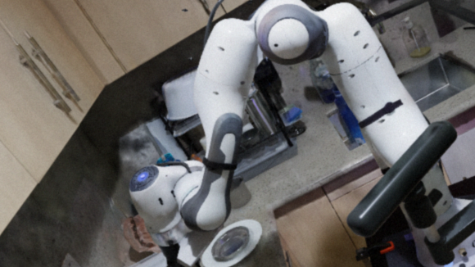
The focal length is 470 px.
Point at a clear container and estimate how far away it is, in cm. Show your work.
Location: (418, 34)
Opposite edges: (406, 17), (422, 57)
Span in the image = √((422 − 406)² + (57 − 17)²) = 43 px
Physical span ≈ 17.6 cm
Depth = focal length × physical span / span in the image = 470 × 17.6 / 43 = 192.4 cm
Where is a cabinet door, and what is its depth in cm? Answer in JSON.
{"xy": [29, 130], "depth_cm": 107.8}
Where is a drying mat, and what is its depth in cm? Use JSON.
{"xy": [261, 166], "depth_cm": 190.4}
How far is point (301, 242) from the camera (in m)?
1.726
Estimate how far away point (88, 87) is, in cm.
154.4
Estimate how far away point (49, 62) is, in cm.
129.1
